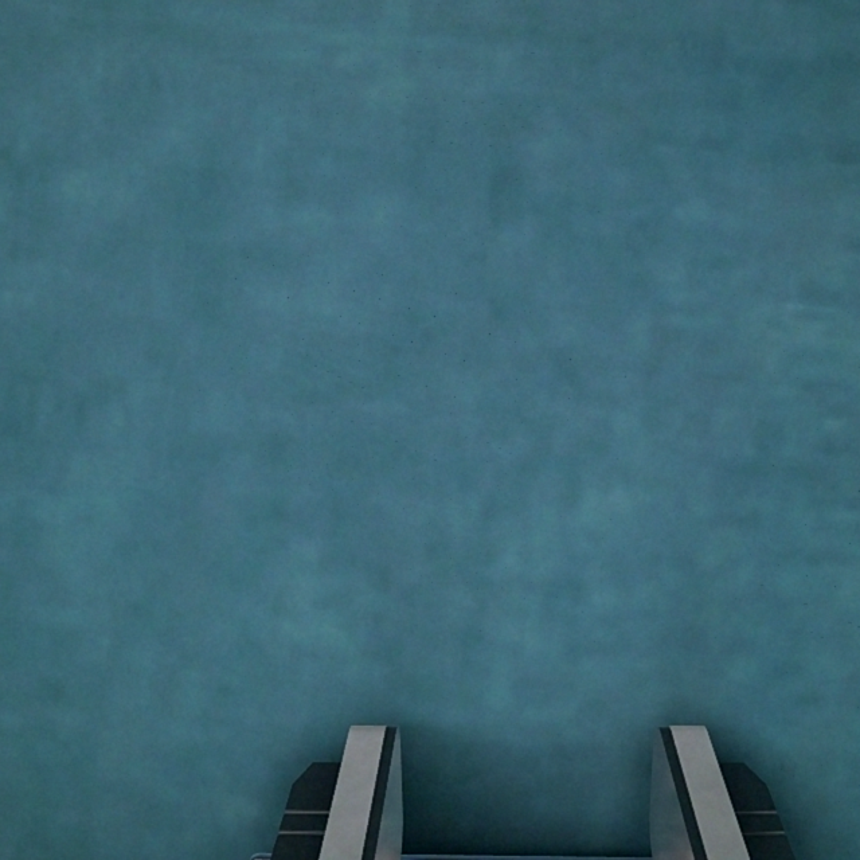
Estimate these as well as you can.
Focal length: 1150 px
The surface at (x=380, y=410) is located 6 cm from the end effector's fingertips.
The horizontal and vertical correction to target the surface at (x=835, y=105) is 5 cm to the right and 9 cm up.
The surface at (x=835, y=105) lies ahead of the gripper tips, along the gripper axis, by 5 cm.
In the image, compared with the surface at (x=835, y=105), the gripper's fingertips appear lower.
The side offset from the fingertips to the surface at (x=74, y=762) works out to 7 cm to the left.
